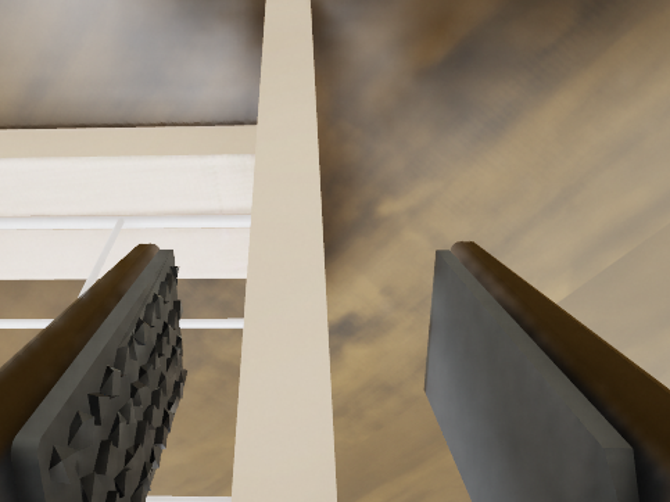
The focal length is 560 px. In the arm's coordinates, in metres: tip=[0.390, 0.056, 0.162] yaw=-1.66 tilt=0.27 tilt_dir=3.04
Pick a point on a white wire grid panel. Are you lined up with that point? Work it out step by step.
White wire grid panel: at (85, 222)
Going straight down, the gripper lands at: (298, 96)
Offset right in the picture ≈ -0.069 m
Offset up in the picture ≈ -0.030 m
Picture right, in the arm's axes = (cos(yaw), sin(yaw)) = (cos(-1.66), sin(-1.66)) = (-0.089, -0.996)
Picture up, in the arm's axes = (-sin(yaw), cos(yaw)) = (0.996, -0.089)
Move = offset right · picture right + offset up · picture up = -0.069 · (-0.089, -0.996) + (-0.030) · (0.996, -0.089) = (-0.024, 0.071) m
New position = tip + move = (0.390, 0.056) + (-0.024, 0.071) = (0.366, 0.127) m
Distance to move = √((-0.024)² + 0.071²) = 0.075 m
Lined up (within 0.02 m)? 0.075 ≥ 0.02, so no
